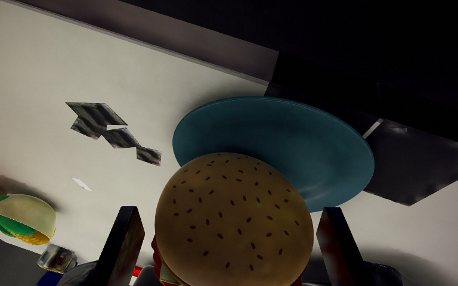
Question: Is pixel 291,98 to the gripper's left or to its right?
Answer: Right.

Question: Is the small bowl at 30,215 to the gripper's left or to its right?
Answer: Left.

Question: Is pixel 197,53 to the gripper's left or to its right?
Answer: Left.

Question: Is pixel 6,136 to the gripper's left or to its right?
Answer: Left.

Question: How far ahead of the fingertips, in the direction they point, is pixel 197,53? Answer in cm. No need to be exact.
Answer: 2 cm.

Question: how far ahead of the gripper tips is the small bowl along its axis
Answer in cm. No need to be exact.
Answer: 11 cm.

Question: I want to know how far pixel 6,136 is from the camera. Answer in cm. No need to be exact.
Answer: 22 cm.

